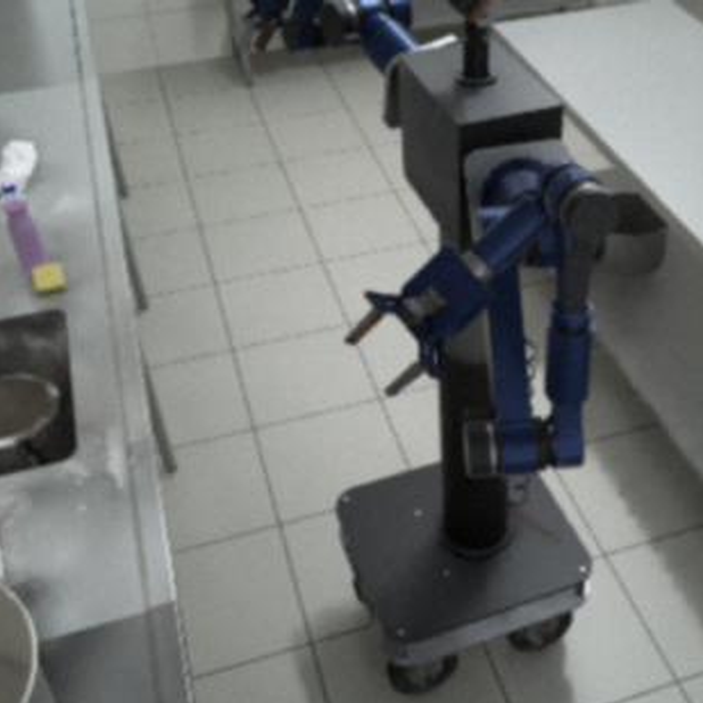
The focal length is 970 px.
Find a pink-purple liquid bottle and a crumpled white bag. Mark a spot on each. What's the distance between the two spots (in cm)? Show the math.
Pink-purple liquid bottle: pixel (21, 224), depth ≈ 220.9 cm
Crumpled white bag: pixel (19, 171), depth ≈ 258.7 cm
Offset across the image ≈ 26.5 cm
Depth offset = 258.7 - 220.9 = 37.8 cm
Straight-line distance = √(offset across the image² + depth offset²) = √(26.5² + 37.8²) = 46.2 cm
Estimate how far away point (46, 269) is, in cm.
226.3
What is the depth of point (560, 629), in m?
2.526
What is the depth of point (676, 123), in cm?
284.5
